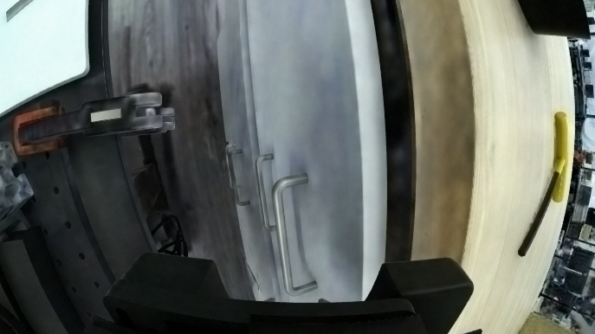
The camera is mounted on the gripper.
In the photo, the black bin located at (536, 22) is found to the right of the gripper.
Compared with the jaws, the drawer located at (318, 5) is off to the right.
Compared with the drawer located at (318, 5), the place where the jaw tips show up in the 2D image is lower.
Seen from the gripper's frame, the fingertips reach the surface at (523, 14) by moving 0.182 meters to the right, 0.211 meters up and 0.044 meters forward.
